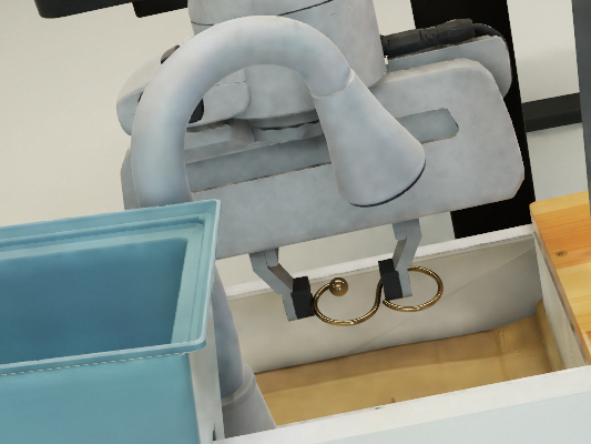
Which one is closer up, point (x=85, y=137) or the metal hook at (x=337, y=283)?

metal hook at (x=337, y=283)

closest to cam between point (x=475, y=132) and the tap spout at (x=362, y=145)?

tap spout at (x=362, y=145)

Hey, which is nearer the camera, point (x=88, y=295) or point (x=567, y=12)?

point (x=88, y=295)

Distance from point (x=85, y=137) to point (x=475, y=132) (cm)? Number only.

201.1

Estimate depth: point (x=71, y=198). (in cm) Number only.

223.8

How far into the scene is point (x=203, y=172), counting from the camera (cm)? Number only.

56.7

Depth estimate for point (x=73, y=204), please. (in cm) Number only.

221.0

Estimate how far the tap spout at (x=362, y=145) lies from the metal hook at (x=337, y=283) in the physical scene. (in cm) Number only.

15.4

